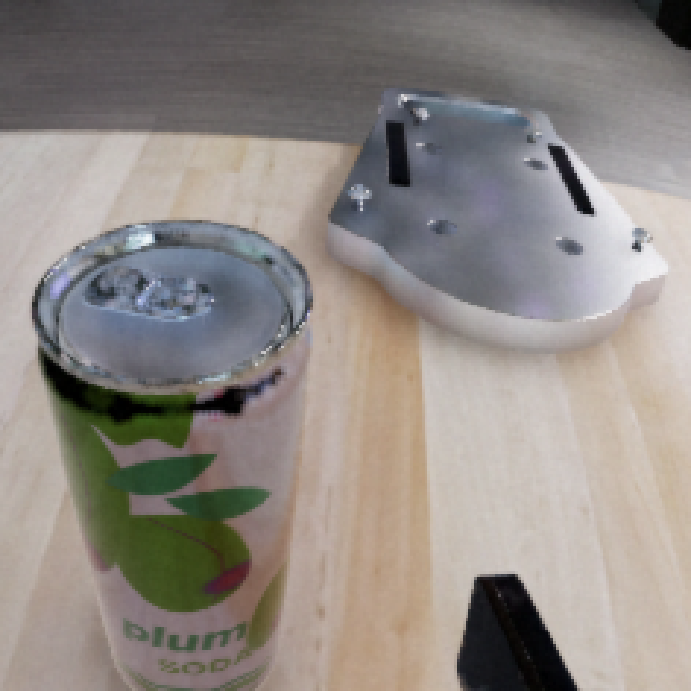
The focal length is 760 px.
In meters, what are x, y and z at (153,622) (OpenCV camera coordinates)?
(-0.044, 0.064, 0.163)

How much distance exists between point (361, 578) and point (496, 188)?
0.878 feet

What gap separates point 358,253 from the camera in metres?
0.38

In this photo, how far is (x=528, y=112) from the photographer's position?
54.7 centimetres

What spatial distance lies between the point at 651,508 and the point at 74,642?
0.23 m

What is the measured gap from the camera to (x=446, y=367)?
1.111ft

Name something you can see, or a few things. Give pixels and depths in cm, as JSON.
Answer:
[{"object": "slim drink can", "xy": [177, 326], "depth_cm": 13.2}, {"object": "silver metal platform", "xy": [516, 235], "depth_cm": 39.6}]

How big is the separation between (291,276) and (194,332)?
2.5 centimetres

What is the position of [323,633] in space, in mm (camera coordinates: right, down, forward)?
(-6, 91, 230)

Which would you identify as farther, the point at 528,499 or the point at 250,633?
the point at 528,499

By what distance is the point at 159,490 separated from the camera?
0.13 m

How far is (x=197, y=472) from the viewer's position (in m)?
0.13

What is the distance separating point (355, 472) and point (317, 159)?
0.872ft

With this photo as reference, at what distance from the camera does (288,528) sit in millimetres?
166

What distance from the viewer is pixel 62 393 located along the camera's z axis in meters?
0.12

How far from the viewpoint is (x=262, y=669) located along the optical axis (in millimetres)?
198

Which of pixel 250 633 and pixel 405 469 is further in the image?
pixel 405 469
